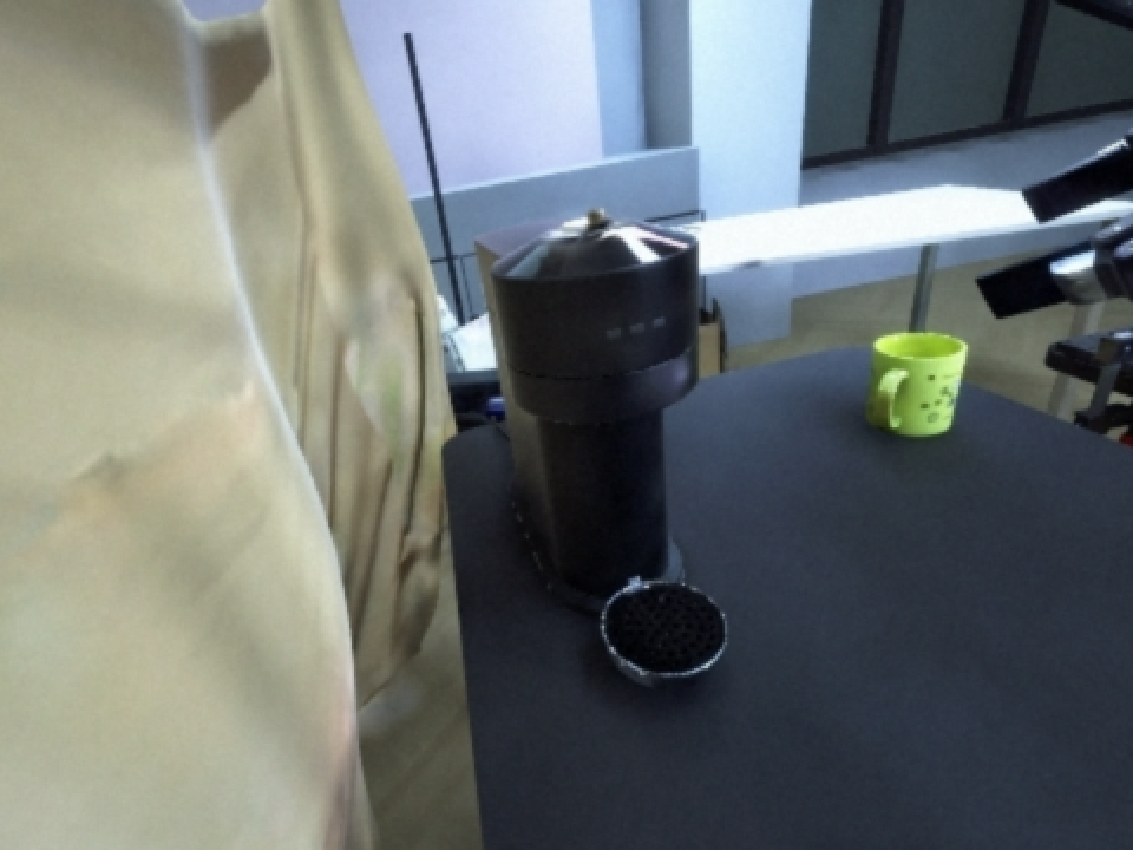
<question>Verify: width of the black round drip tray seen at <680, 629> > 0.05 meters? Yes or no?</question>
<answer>Yes</answer>
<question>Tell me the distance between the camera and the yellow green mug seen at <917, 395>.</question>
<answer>About 0.611 meters from the camera.</answer>
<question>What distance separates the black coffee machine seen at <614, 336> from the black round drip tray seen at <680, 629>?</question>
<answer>My estimate is 0.225 meters.</answer>
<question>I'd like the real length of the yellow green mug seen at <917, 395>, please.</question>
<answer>I'd say 0.126 meters.</answer>
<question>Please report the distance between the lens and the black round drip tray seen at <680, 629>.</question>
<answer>That's 0.405 meters.</answer>
